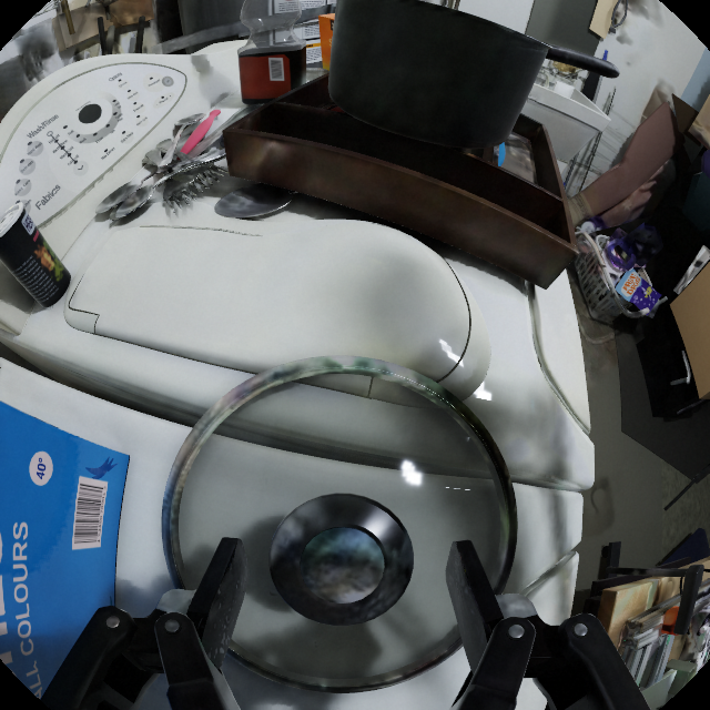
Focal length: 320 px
Quick one: the point at (66, 520) nearer the lens than the point at (188, 404)? Answer yes or no.
=> Yes.
Range to the metal spoon seen at (259, 204)? Reply in plain English.
=> Maybe 244 mm.
Is the point at (171, 446) at a shallower depth than the point at (625, 277)? Answer yes or no.
=> Yes.
